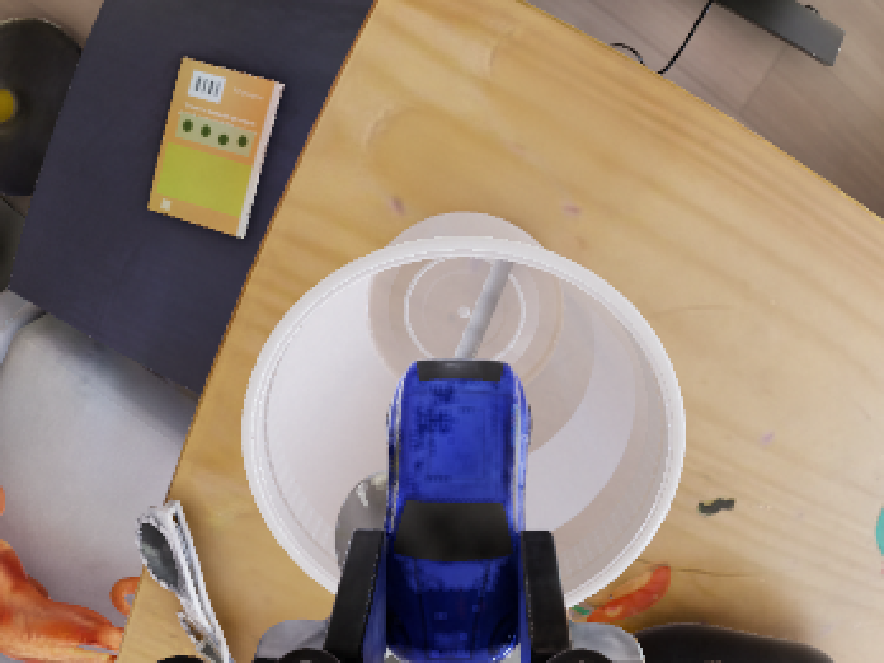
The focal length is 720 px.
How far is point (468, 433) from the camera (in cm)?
14.7
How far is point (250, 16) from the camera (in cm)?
77.0
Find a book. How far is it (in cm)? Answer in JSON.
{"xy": [212, 105], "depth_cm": 78.6}
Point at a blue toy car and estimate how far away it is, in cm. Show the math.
Pixel: (463, 433)
Edge pixels: (386, 513), (525, 517)
Size in the image = √((525 − 386)² + (517 − 513)²) = 139 px
Physical size ≈ 2.9 cm
Distance from the camera = focal length × physical size / size in the image = 720 × 2.9 / 139 = 15.0 cm
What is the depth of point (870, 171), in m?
1.225
